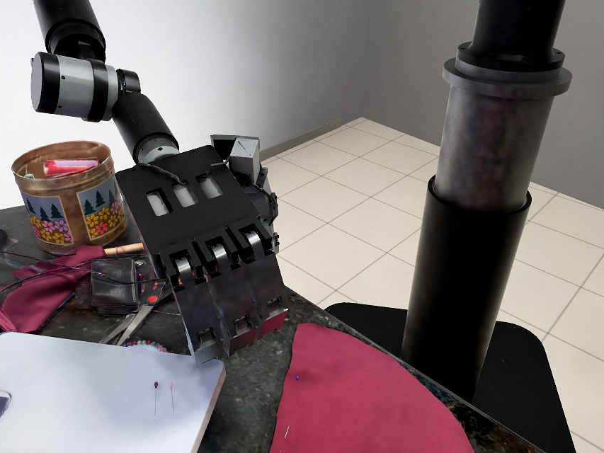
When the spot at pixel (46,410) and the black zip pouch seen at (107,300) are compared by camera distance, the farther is the black zip pouch seen at (107,300).
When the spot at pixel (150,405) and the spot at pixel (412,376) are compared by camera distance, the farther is the spot at pixel (412,376).
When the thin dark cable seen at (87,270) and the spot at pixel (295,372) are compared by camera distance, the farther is the thin dark cable seen at (87,270).
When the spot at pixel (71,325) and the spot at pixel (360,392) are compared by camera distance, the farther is the spot at pixel (71,325).
